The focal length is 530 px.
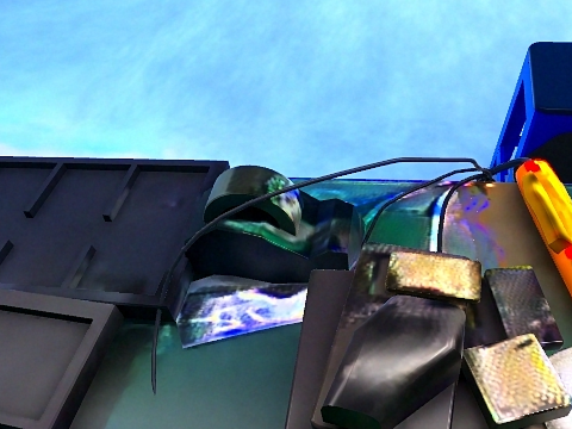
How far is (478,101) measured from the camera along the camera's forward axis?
70.28 inches

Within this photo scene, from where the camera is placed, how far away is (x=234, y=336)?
0.45 m

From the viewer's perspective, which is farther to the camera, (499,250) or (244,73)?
(244,73)

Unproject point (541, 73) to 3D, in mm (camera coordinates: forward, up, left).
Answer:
(1147, 308, -558)

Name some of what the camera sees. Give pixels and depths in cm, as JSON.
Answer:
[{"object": "electric screwdriver", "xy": [567, 248], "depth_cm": 42.3}, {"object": "dark rectangular block", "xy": [510, 306], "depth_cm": 33.0}, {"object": "black cord", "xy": [443, 212], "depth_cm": 50.1}, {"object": "beige rectangular block", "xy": [515, 373], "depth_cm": 29.3}]

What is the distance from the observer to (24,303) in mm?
465

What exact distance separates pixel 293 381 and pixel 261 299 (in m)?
0.14

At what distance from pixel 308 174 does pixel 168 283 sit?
122.7cm

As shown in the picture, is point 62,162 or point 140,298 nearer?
point 140,298

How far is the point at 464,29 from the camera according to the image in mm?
2128

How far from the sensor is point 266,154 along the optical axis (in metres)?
1.75

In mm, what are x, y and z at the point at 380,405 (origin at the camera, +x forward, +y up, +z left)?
(264, -96, -47)

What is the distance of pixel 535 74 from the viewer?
1148 mm

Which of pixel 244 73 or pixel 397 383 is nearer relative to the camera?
pixel 397 383

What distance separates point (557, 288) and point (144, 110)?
183.3 cm

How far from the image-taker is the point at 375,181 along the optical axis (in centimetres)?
55.0

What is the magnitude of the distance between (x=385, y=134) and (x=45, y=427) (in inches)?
58.98

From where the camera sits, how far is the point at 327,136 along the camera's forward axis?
176.8cm
